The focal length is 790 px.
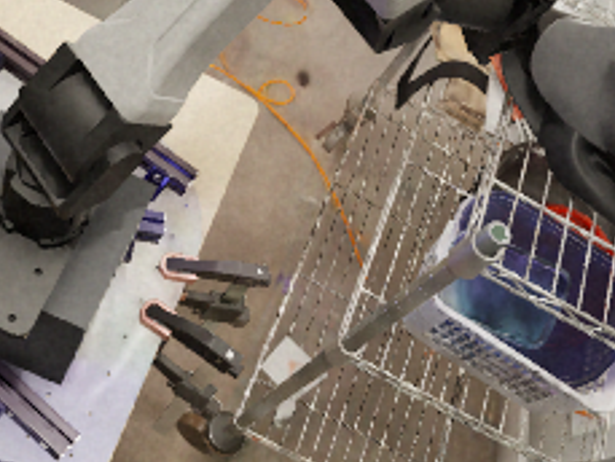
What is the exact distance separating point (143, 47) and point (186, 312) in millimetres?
1269

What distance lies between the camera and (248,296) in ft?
5.79

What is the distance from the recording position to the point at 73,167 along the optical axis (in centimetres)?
48.5

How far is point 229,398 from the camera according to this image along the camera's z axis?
1.64m

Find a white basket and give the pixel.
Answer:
[487,372]

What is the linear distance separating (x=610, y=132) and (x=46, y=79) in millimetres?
549

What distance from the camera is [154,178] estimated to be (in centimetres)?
81.0

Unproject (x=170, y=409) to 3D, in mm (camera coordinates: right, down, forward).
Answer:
(-158, 203, 884)

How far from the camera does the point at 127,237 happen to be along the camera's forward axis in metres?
0.61

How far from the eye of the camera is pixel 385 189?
206.4cm

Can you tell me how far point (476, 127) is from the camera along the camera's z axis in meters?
1.26

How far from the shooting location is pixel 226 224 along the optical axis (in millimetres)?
1827

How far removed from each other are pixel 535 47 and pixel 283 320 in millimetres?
1057

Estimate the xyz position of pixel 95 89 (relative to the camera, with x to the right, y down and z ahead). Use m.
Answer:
(-0.135, -0.089, 0.489)
